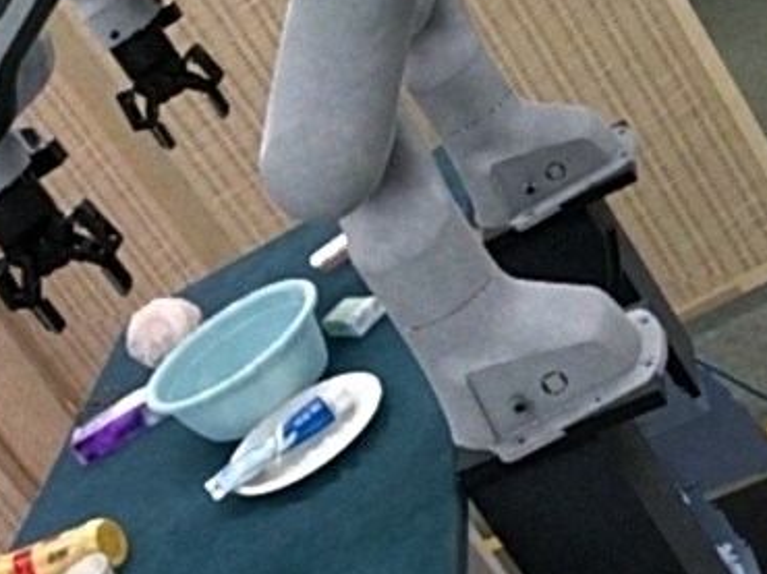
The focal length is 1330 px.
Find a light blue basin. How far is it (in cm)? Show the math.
Pixel: (272, 353)
Endpoints: (176, 416), (312, 314)
Size in pixels = √((312 − 176)² + (416 − 314)²) = 170 px
Actual size ≈ 21.1 cm
Distance from the camera = focal length × actual size / size in pixels = 1330 × 21.1 / 170 = 165.1 cm
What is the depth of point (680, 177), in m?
2.56
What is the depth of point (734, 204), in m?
2.57
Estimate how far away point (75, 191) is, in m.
2.69
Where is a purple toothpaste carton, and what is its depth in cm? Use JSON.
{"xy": [125, 413], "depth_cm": 188.4}
